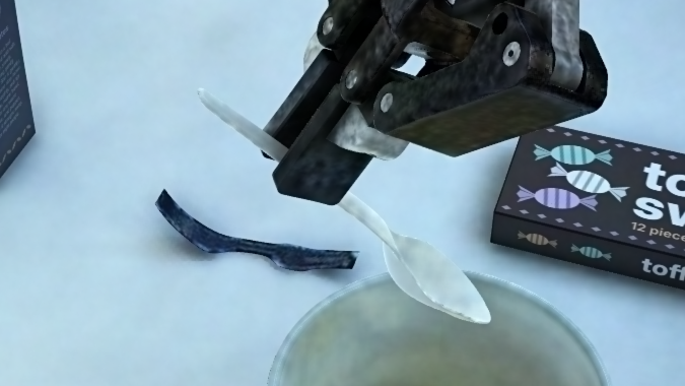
### Tell me by how much the candy package at (671, 244) is farther from the camera than the white spoon at (424, 281).
[A] 0.167 m [B] 0.271 m
[A] 0.167 m

### Depth estimate for the surface at (243, 246), please.
[A] 0.721 m [B] 1.249 m
[A] 0.721 m

### Tell me the distance from the camera to the surface at (515, 23).
[A] 0.600 m [B] 0.933 m [C] 0.386 m
[C] 0.386 m

### How big is the depth gap between the surface at (262, 336) and the surface at (573, 333)?
[A] 0.113 m [B] 0.051 m [C] 0.168 m [D] 0.076 m
[A] 0.113 m

### Checking: how far is the surface at (177, 255) from my camera right now?
[A] 1.093 m [B] 0.719 m
[B] 0.719 m

